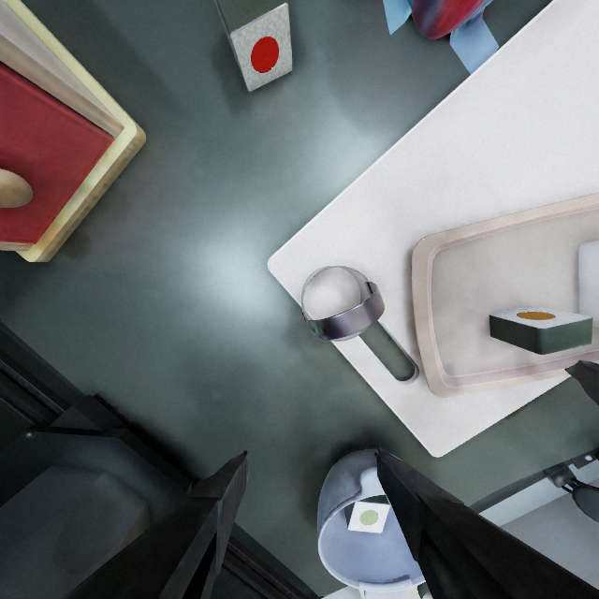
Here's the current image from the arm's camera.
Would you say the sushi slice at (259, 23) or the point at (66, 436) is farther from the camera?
The point at (66, 436).
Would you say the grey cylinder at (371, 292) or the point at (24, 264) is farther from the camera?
The point at (24, 264).
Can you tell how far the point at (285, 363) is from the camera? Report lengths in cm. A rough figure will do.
19cm.
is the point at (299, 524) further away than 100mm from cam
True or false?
True.
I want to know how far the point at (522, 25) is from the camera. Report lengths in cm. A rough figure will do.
13cm.
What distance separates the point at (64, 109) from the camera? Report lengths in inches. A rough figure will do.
4in.
